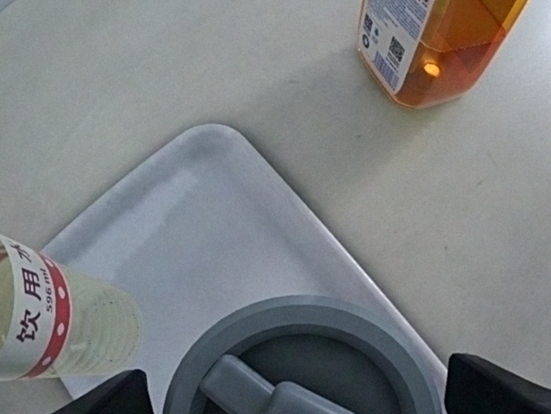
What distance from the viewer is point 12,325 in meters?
0.110

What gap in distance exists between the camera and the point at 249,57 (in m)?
0.315

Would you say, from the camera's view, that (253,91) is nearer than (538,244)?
No

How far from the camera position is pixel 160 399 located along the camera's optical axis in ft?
0.732

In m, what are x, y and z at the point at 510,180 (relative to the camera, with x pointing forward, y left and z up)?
(0.268, -0.173, 0.025)

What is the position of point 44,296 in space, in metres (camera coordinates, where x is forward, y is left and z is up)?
(0.130, 0.085, -0.029)

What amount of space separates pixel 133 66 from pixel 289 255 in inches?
8.30

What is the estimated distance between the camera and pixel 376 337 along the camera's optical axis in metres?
0.098

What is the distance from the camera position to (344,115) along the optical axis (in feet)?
0.955

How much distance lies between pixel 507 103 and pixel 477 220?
116 millimetres

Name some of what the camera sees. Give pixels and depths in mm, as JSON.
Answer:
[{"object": "flask", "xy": [317, 397], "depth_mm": 92}]

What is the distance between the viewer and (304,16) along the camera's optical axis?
33.1 cm

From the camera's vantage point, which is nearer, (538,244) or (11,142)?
(538,244)

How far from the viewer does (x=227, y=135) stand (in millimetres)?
274

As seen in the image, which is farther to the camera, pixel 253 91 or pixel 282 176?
pixel 253 91

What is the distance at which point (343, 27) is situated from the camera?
1.066ft

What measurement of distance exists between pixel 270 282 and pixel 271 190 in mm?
59

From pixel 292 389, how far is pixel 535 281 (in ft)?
0.761
